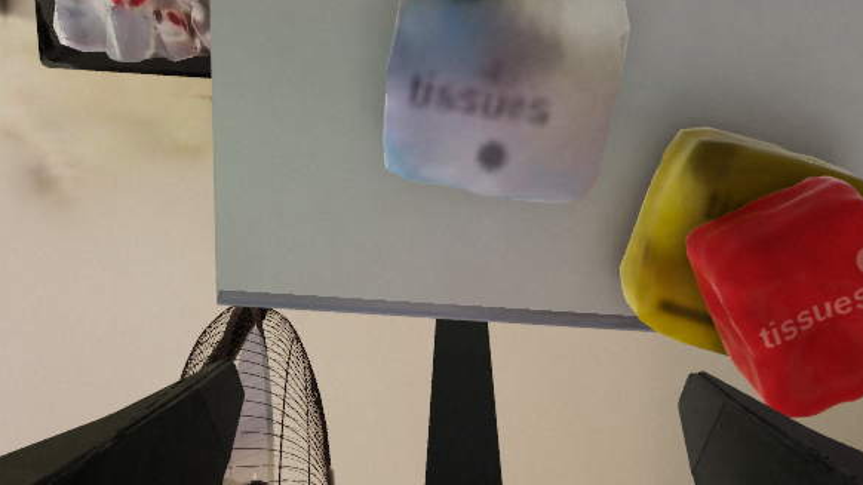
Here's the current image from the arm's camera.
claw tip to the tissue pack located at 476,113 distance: 0.205 m
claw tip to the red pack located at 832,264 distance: 0.210 m
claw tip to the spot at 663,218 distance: 0.241 m
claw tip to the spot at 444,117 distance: 0.205 m
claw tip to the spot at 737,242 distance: 0.199 m
